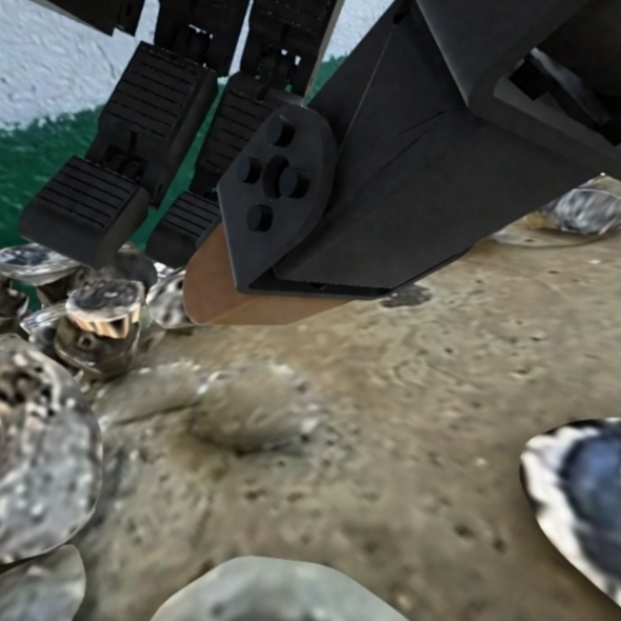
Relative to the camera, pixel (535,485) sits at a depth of 104mm.
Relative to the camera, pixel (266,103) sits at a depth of 142mm.
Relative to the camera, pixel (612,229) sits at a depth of 237mm.
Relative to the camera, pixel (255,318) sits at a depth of 91mm.
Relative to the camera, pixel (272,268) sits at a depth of 74mm.
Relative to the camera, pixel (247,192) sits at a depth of 65mm.
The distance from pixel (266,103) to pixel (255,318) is 87mm.
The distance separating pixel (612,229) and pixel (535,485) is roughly 182mm.
